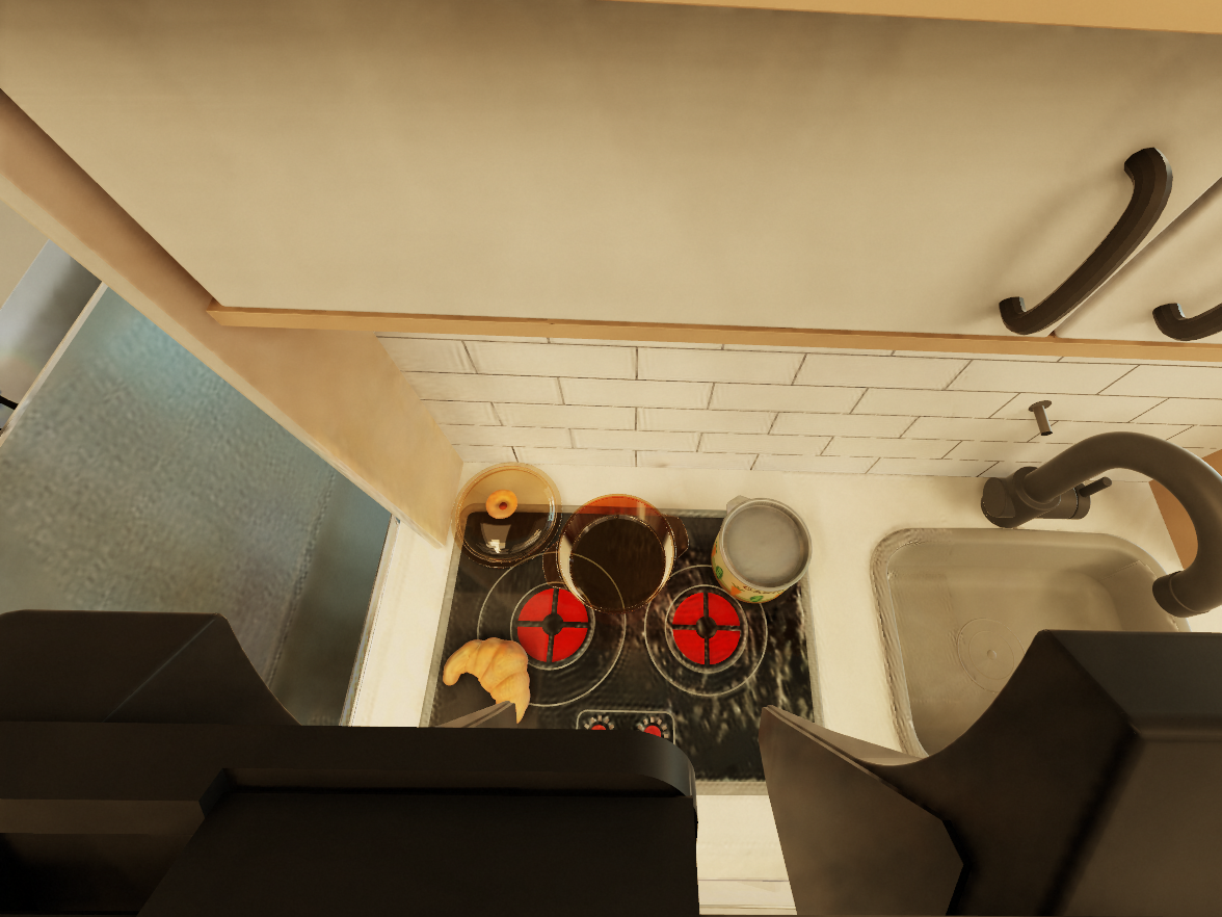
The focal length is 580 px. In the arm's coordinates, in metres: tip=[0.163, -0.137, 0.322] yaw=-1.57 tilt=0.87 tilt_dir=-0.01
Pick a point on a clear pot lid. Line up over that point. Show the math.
Clear pot lid: pixel (505, 523)
Where the gripper would land: (637, 713)
Gap right in the image ≈ -0.106 m
Gap up in the image ≈ 0.127 m
Image right, in the arm's axes = (cos(yaw), sin(yaw)) = (cos(-1.57), sin(-1.57)) = (0.001, -1.000)
Image up, in the arm's axes = (-sin(yaw), cos(yaw)) = (1.000, 0.001)
Move = gap right × image right + gap up × image up = -0.106 × (0.001, -1.000) + 0.127 × (1.000, 0.001) = (0.127, 0.106) m
Target = tip + move = (0.163, -0.137) + (0.127, 0.106) = (0.290, -0.031) m
Length of the move = √(0.127² + 0.106²) = 0.165 m
Lined up before the move (within 0.02 m)? 0.165 ≥ 0.02, so no
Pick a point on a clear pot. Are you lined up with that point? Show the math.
Clear pot: pixel (618, 568)
Where the gripper would land: (637, 713)
Gap right in the image ≈ -0.018 m
Gap up in the image ≈ 0.099 m
Image right, in the arm's axes = (cos(yaw), sin(yaw)) = (cos(-1.57), sin(-1.57)) = (0.001, -1.000)
Image up, in the arm's axes = (-sin(yaw), cos(yaw)) = (1.000, 0.001)
Move = gap right × image right + gap up × image up = -0.018 × (0.001, -1.000) + 0.099 × (1.000, 0.001) = (0.099, 0.018) m
Target = tip + move = (0.163, -0.137) + (0.099, 0.018) = (0.262, -0.119) m
Length of the move = √(0.099² + 0.018²) = 0.101 m
Lined up (within 0.02 m)? 0.101 ≥ 0.02, so no
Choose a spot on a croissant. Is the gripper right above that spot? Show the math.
Croissant: pixel (498, 675)
Where the gripper would land: (637, 713)
Gap right in the image ≈ -0.094 m
Gap up in the image ≈ 0.021 m
Image right, in the arm's axes = (cos(yaw), sin(yaw)) = (cos(-1.57), sin(-1.57)) = (0.001, -1.000)
Image up, in the arm's axes = (-sin(yaw), cos(yaw)) = (1.000, 0.001)
Move = gap right × image right + gap up × image up = -0.094 × (0.001, -1.000) + 0.021 × (1.000, 0.001) = (0.021, 0.094) m
Target = tip + move = (0.163, -0.137) + (0.021, 0.094) = (0.184, -0.043) m
Length of the move = √(0.021² + 0.094²) = 0.096 m
Lined up (within 0.02 m)? 0.096 ≥ 0.02, so no
